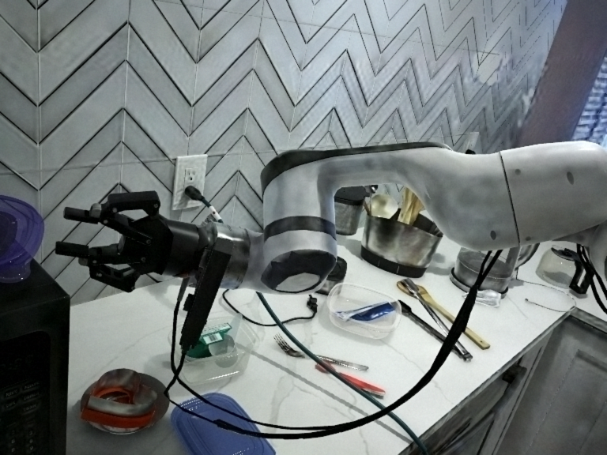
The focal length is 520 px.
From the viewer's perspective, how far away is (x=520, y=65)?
2.084 meters

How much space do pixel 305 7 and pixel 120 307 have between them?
2.513 ft

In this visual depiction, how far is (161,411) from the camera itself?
2.696 ft

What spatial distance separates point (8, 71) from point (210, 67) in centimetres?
37.6

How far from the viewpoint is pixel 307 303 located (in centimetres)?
121.8

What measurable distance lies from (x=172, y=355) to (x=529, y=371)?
119.5 centimetres

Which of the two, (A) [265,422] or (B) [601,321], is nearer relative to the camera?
(A) [265,422]

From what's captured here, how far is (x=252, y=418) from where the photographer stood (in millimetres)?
867

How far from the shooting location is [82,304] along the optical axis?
1059 mm

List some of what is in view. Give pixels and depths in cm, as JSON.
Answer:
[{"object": "steel utensil pot", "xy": [389, 254], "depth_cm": 143.4}, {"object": "clear plastic container", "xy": [350, 296], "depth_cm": 127.0}, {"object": "teal cable", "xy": [262, 298], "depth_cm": 100.7}]

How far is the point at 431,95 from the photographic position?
1696 millimetres

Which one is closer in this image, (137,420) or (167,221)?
(167,221)

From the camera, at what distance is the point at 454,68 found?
1.728 metres

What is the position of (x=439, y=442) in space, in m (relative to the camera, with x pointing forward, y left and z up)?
(1.105, -0.288, -0.458)

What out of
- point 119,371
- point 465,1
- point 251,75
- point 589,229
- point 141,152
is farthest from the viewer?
point 465,1

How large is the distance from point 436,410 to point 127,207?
2.250 ft

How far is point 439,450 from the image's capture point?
1.107m

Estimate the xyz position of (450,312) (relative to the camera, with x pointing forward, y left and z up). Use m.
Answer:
(1.318, -0.372, -0.216)
